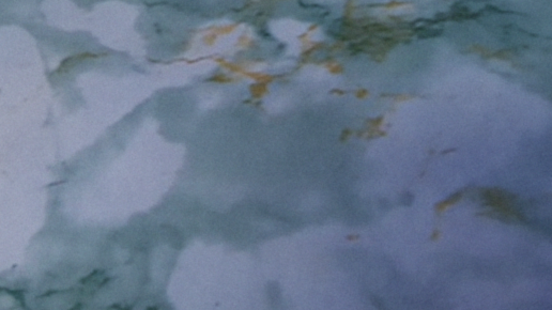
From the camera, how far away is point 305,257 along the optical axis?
195mm

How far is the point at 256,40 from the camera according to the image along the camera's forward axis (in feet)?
0.72

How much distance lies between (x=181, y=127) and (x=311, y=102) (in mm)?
40

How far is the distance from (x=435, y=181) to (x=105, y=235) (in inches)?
3.73

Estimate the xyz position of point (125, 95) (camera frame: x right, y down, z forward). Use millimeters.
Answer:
(-45, -18, 229)

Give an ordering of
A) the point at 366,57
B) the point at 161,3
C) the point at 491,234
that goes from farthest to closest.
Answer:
the point at 161,3
the point at 366,57
the point at 491,234

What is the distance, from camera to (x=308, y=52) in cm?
21.1

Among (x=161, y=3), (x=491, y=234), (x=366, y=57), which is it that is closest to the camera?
(x=491, y=234)

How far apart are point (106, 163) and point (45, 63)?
1.69 inches

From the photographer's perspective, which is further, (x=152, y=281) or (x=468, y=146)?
(x=152, y=281)

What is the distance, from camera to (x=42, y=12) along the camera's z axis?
249 mm

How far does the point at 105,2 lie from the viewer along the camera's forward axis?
24.1cm

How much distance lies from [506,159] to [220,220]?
0.254 feet

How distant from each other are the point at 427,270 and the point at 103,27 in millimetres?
127

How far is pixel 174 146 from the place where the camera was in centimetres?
21.8

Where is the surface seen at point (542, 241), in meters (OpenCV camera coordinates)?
(0.063, 0.021, 0.176)

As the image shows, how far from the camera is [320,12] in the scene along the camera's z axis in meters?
0.21

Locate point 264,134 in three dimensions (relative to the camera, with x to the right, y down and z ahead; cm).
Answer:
(-0.3, -0.6, 20.9)

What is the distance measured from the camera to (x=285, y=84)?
21.1 cm

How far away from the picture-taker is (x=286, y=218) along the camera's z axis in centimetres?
20.0

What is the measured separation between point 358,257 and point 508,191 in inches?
1.60

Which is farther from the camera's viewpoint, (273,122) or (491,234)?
(273,122)

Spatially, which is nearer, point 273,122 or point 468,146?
point 468,146
